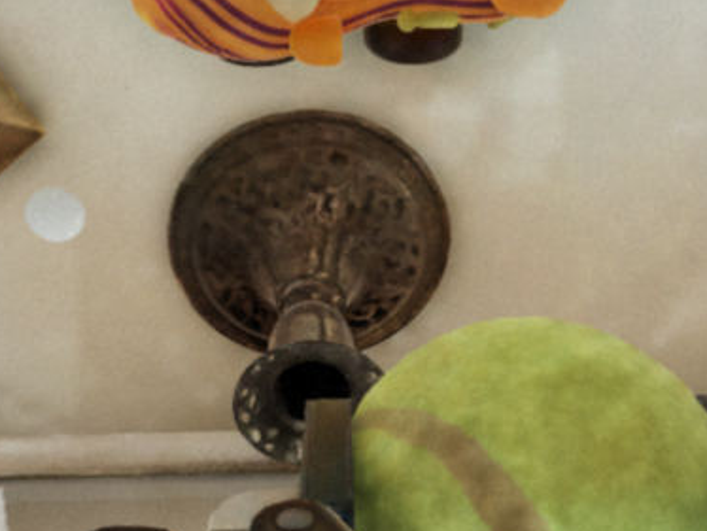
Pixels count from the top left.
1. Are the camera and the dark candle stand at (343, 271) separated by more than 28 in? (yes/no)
no
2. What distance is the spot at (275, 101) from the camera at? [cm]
31.2
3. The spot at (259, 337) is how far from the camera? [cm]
34.9
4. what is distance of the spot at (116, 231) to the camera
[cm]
33.3
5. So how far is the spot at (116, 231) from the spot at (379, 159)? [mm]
91
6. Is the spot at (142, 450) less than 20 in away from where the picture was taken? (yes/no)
yes
